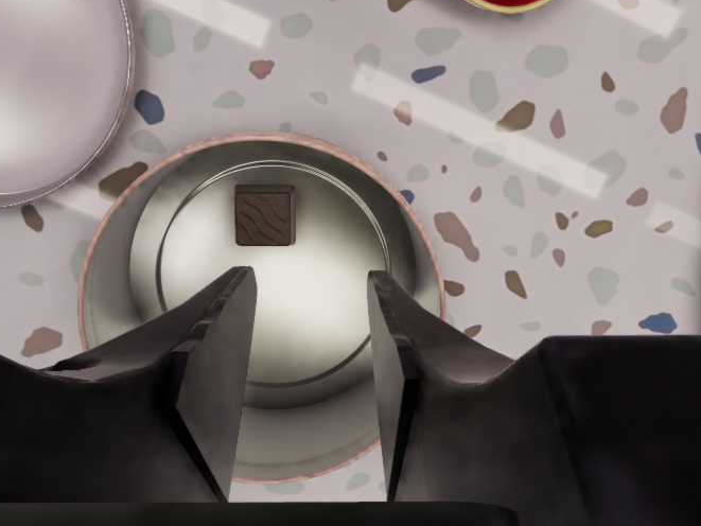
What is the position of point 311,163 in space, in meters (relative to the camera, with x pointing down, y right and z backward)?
(-0.045, -0.018, -0.242)

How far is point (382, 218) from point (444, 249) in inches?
1.40

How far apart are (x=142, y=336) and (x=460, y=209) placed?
0.192m

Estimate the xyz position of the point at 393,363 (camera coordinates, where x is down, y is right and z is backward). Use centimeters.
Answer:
(1.8, 0.7, -9.5)

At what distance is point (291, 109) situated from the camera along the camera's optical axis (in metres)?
0.241

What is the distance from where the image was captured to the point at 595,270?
0.270 m

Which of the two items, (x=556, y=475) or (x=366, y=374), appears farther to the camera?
(x=366, y=374)

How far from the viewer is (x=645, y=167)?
0.853ft

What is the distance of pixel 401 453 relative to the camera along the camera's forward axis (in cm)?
10.3

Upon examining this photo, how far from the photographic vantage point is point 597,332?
278 millimetres

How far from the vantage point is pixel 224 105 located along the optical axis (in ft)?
0.784

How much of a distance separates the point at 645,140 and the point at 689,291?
80 millimetres

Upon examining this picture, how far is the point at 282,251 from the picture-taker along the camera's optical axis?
25.0 centimetres

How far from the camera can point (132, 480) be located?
0.070m

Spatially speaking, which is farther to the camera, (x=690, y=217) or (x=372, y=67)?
(x=690, y=217)

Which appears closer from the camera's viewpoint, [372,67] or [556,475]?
[556,475]

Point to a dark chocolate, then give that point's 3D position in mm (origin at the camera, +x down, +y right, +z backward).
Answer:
(277, 215), at (-20, -32, -232)

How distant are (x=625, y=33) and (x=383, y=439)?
220mm
